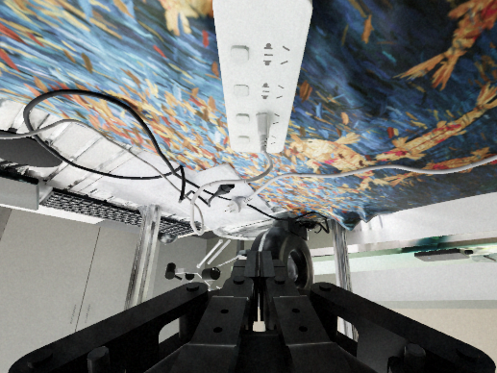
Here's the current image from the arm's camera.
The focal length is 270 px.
[request] How far forward until the jaws are level with the white power strip at pixel (260, 50)? Use metres. Format: JSON
[reply] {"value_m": 0.096}
[request] How far left or right of the fingertips is the white power strip at pixel (260, 50)? Use metres. Format: JSON Positive means left.
[reply] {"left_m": -0.002}
[request] Still short of the black power cable at pixel (183, 177) after the jaws advance 0.6 metres straight ahead? Format: JSON
[reply] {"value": false}
[request] Shift needed to aim at the black power cable at pixel (183, 177), excluding any forward motion? Use metres. Format: JSON Count left and down as positive.
[reply] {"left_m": 0.125, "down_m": -0.033}
[request] Robot, how far are your fingertips from pixel (375, 6)? Use metres. Format: JSON
[reply] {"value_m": 0.230}
[request] What is the Euclidean distance from the gripper fingertips to pixel (330, 135)? Use metres. Format: JSON
[reply] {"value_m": 0.284}
